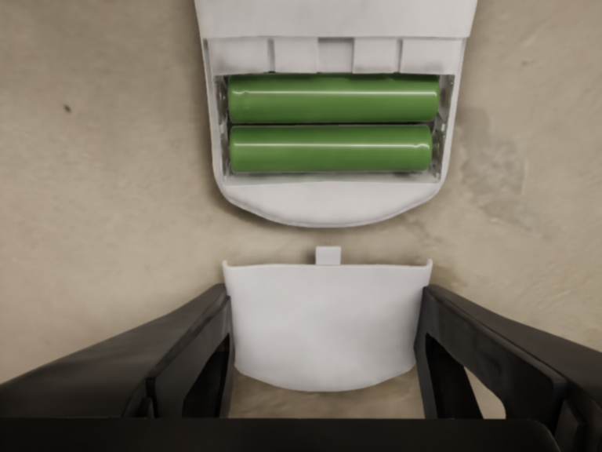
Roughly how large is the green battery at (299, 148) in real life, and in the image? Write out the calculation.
True span ≈ 4.4 cm
Edge pixels: (227, 149), (432, 148)
Apparent span = √((432 - 227)² + (149 - 148)²) = 205 px
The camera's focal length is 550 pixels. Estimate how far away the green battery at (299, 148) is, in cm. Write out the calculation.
Distance = focal length · true span / apparent span = 550 · 4.4 / 205 = 11.8 cm
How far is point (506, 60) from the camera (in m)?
0.125
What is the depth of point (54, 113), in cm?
12.8
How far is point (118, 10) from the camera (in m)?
0.119
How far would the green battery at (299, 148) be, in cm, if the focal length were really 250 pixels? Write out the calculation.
Distance = focal length · true span / apparent span = 250 · 4.4 / 205 = 5.4 cm
